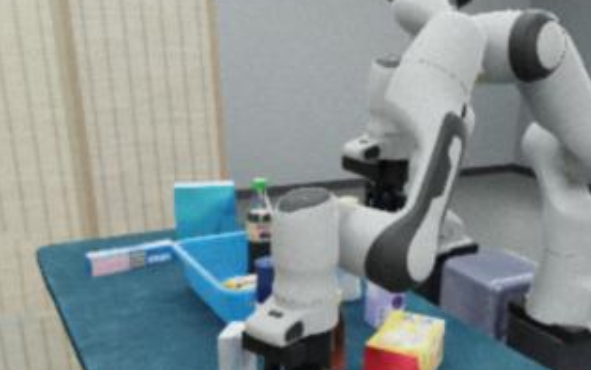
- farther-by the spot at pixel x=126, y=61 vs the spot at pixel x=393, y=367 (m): 1.0
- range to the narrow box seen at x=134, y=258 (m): 1.6
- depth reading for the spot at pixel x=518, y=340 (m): 1.3
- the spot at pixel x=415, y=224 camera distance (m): 0.8
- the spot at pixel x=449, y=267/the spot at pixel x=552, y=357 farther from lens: spot at pixel x=449, y=267
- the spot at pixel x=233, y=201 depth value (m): 1.8
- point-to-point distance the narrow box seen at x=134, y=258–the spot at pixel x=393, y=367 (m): 0.8
